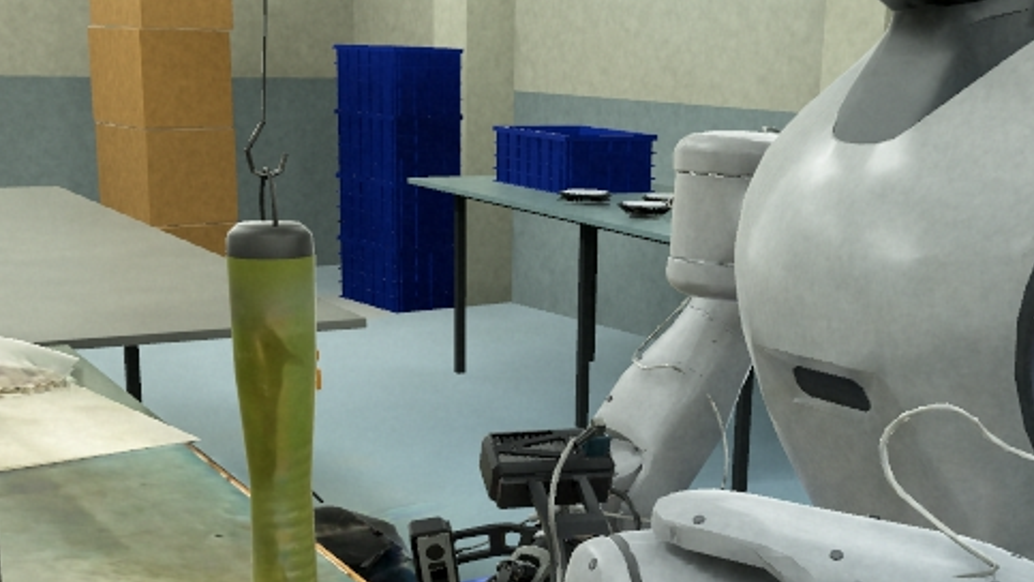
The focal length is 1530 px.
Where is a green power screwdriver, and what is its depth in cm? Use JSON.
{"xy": [287, 525], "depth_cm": 79.3}
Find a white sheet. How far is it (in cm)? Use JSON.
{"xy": [52, 437], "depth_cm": 219.3}
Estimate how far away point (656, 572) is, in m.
0.633
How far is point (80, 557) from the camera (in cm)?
172.1
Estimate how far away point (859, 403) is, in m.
0.911
